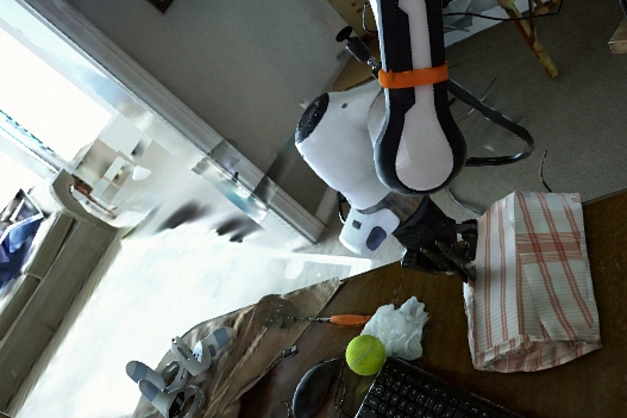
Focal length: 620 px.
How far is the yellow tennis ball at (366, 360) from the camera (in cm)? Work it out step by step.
Actual span: about 6.3 cm
Edges: (366, 334), (366, 375)
Span in pixels = 375 - 334 = 41 px
Distance = focal length * actual span / span in pixels = 620 * 6.3 / 41 = 95.3 cm
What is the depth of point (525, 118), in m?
2.53
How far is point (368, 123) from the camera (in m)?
0.72
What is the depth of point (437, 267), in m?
0.90
